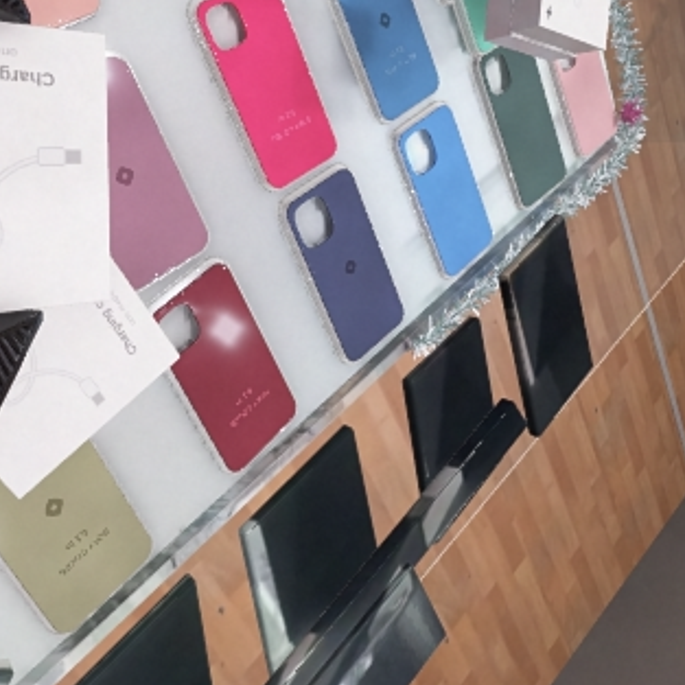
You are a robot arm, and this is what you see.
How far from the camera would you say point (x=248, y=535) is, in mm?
about 312 mm
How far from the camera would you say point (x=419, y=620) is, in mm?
about 365 mm
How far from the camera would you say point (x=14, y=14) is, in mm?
about 145 mm
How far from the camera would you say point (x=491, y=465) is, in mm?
about 388 mm
